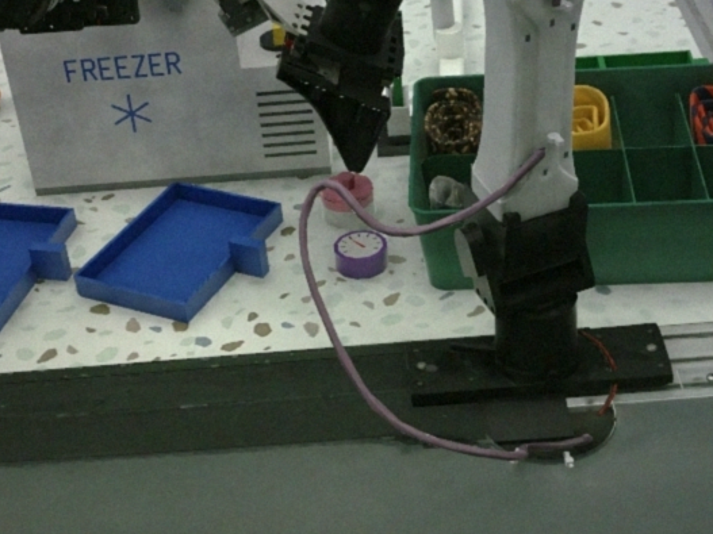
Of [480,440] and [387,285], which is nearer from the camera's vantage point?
[480,440]

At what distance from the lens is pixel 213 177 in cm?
138.1

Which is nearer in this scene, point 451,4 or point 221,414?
point 221,414

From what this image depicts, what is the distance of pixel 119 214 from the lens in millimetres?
1352

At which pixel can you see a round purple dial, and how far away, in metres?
[370, 250], 1.233 metres

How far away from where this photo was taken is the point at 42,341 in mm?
1198

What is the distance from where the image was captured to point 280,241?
1293mm

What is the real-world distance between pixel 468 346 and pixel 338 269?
183mm

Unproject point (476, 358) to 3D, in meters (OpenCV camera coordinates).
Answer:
(0.093, 0.071, 1.110)

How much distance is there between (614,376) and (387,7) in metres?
0.350

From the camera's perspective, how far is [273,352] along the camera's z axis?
3.793ft

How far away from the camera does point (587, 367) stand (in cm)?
108.9

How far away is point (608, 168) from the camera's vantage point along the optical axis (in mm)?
1258

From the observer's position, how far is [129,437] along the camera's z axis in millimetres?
1080

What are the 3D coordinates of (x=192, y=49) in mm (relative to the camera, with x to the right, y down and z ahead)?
(-148, -197, 1303)

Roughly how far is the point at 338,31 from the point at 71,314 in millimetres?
330

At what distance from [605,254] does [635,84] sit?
0.233 m

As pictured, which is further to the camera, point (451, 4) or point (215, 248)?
point (451, 4)
